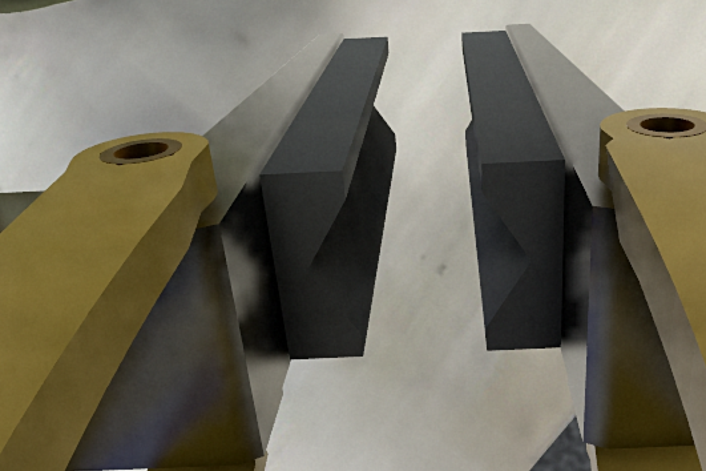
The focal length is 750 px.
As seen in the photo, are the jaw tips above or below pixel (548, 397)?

In the photo, the jaw tips are above pixel (548, 397).

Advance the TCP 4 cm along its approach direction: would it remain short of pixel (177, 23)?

yep

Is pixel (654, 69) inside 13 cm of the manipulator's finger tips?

yep

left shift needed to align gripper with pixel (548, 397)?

nope

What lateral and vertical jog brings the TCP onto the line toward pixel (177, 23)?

6.4 cm to the left and 0.2 cm up to line up with pixel (177, 23).

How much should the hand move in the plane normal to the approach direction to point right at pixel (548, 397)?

To line the gripper up with pixel (548, 397) in its own frame, it should move 3.2 cm to the right and 9.4 cm down.

